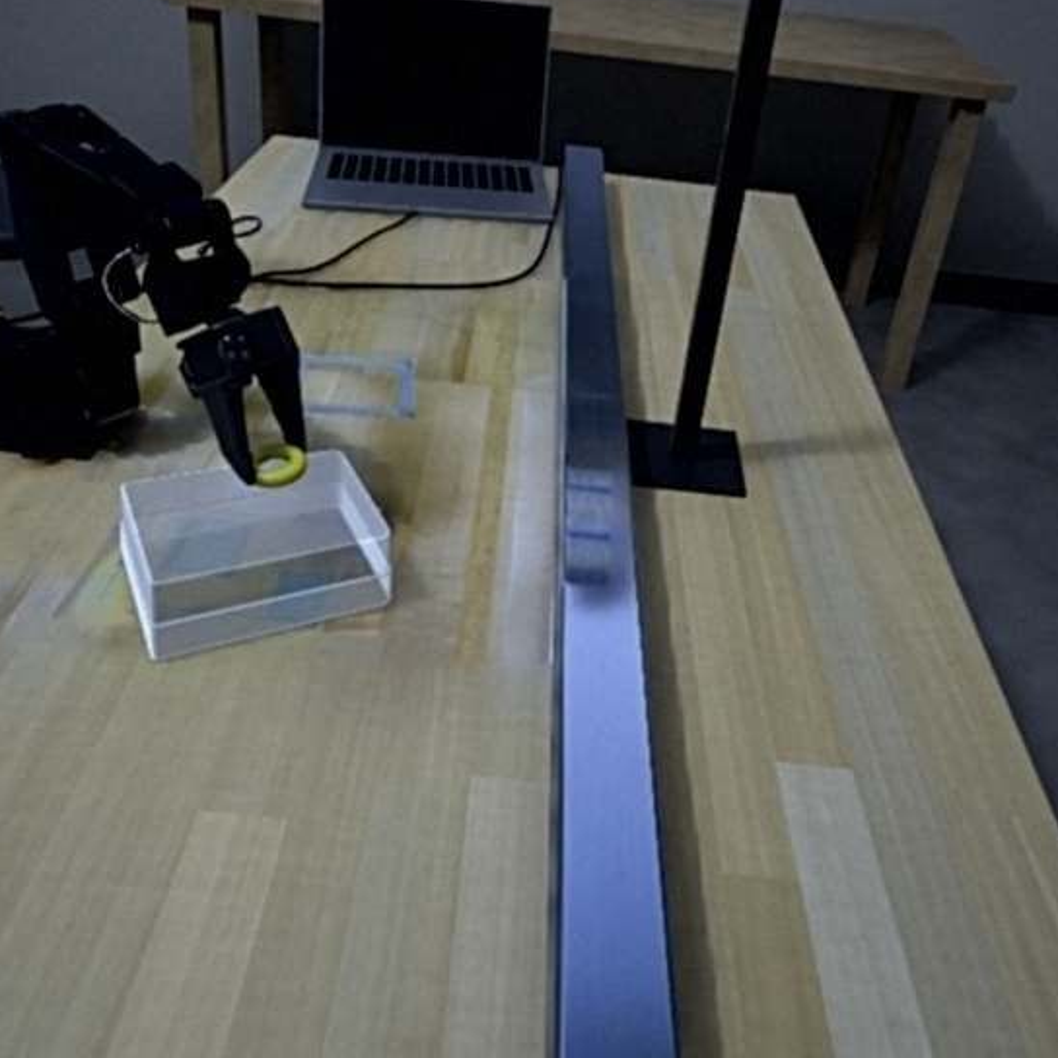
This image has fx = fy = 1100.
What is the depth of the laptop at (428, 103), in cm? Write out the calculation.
Physical span ≈ 30.5 cm
Edge pixels: (319, 96), (546, 111)
Apparent span = √((546 - 319)² + (111 - 96)²) = 227 px
Depth = focal length × physical span / apparent span = 1100 × 30.5 / 227 = 147.8 cm
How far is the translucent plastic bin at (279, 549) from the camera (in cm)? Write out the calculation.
Physical span ≈ 15.6 cm
Edge pixels: (128, 575), (378, 514)
Apparent span = √((378 - 128)² + (575 - 514)²) = 257 px
Depth = focal length × physical span / apparent span = 1100 × 15.6 / 257 = 66.8 cm
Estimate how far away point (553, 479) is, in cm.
86.5
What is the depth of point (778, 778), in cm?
62.3
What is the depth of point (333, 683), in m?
0.650
